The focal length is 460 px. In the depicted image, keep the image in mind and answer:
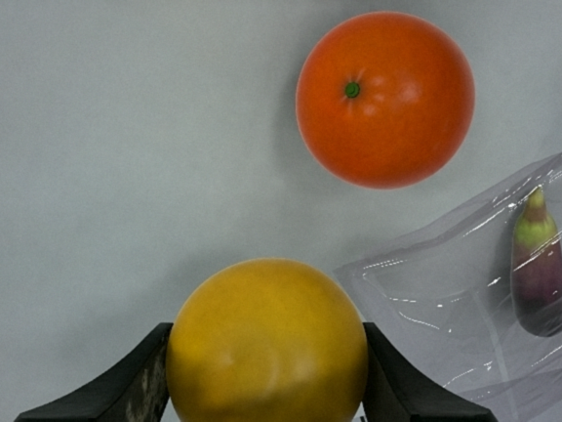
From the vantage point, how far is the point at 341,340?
0.481 feet

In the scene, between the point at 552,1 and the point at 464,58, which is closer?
the point at 464,58

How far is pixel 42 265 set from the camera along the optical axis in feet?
0.846

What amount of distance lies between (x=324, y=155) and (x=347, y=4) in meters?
0.075

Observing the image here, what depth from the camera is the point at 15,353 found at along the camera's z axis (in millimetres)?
297

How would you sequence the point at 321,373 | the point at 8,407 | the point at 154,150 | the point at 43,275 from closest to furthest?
the point at 321,373, the point at 154,150, the point at 43,275, the point at 8,407

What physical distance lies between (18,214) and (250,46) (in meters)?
0.142

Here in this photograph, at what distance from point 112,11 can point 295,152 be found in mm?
114

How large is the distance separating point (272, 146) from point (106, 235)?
10.5cm

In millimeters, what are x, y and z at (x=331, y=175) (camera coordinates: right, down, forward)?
(30, -21, 275)

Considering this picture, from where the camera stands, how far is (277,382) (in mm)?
139

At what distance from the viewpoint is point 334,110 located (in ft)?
0.579

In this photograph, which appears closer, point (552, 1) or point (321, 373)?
point (321, 373)

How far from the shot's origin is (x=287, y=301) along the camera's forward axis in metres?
0.148

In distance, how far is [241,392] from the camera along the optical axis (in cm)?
14.2

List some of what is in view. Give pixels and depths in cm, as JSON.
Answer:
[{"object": "clear zip bag", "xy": [520, 311], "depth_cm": 27.2}, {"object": "round orange-red fruit", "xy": [409, 108], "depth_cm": 16.7}]

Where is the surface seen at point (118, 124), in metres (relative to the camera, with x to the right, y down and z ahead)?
(-0.076, -0.040, 0.217)

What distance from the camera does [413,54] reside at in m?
0.167
